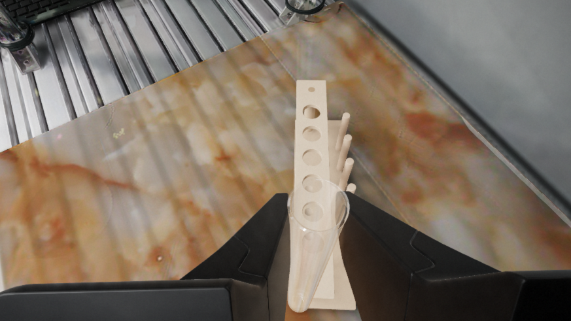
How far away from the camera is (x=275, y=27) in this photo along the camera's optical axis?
56.4 cm

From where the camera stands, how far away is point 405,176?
42.4 cm

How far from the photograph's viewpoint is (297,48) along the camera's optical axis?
538 mm

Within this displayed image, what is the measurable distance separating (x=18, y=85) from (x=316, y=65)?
45.5 centimetres

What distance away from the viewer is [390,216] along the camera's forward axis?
0.084 metres

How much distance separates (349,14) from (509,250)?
421 mm

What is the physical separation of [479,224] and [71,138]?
0.528 meters

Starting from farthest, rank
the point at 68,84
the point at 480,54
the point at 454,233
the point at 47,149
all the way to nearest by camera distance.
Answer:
the point at 68,84, the point at 47,149, the point at 480,54, the point at 454,233

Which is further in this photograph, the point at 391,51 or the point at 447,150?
the point at 391,51

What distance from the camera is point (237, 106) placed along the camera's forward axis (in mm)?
481

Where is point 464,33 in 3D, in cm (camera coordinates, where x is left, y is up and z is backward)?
(-21.9, 15.7, -42.3)

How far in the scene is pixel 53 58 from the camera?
1.809 feet

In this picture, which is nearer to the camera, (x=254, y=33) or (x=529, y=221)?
(x=529, y=221)

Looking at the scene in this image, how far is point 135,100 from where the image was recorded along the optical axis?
0.489 m

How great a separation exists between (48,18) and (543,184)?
2.583 ft

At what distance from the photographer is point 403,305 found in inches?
2.45

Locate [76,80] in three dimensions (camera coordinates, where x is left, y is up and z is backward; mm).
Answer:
(321, 123, -513)
